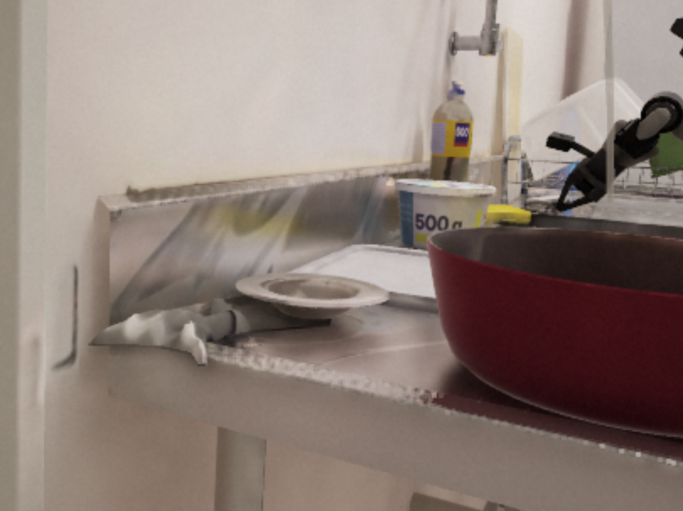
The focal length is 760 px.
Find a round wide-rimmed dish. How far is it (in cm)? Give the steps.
Pixel: (295, 289)
Opposite edges: (248, 295), (389, 295)
Span in pixels = 389 − 248 = 141 px
True span ≈ 11.0 cm
Distance = focal length × true span / span in pixels = 760 × 11.0 / 141 = 59.3 cm
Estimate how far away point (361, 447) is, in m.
0.422
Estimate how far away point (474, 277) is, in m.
0.427
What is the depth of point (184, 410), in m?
0.480
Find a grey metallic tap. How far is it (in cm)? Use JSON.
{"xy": [491, 46], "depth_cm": 119.6}
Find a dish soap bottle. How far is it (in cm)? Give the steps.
Pixel: (449, 162)
Opposite edges: (430, 138), (472, 142)
Span in pixels = √((472 − 430)² + (142 − 138)²) = 42 px
True span ≈ 5.9 cm
Distance = focal length × true span / span in pixels = 760 × 5.9 / 42 = 106.8 cm
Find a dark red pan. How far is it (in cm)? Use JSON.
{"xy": [560, 322], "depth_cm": 38.9}
